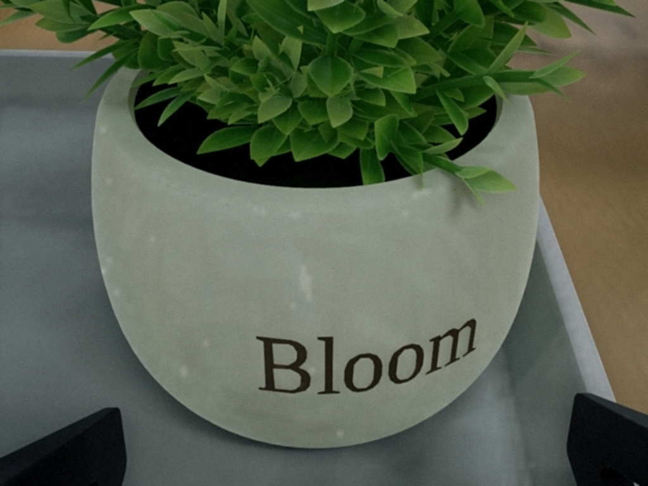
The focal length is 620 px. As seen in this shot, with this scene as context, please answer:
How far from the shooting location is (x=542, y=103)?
316mm

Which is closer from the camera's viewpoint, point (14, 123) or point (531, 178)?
point (531, 178)

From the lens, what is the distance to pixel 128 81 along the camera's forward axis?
0.487ft

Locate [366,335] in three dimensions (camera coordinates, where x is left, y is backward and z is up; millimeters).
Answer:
(-8, -123, -18)

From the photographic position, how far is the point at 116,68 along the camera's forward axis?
0.438 feet

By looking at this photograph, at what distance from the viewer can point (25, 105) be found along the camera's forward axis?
0.993 feet

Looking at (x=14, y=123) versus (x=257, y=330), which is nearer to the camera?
(x=257, y=330)

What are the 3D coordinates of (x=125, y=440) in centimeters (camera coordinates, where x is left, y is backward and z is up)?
(5.3, -16.4, -5.3)

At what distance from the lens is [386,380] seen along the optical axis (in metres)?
0.13

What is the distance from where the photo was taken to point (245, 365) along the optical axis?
0.13 meters

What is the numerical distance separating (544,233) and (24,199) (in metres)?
0.20

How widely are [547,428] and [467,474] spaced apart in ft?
0.08

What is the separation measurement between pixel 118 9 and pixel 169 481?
0.11 metres

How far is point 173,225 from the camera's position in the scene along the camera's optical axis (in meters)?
0.12

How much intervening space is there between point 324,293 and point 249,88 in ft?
0.15

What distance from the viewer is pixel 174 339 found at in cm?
13.3

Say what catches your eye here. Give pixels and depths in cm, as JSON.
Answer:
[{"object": "potted plant", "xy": [379, 162], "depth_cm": 13.7}]

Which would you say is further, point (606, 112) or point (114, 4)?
point (606, 112)
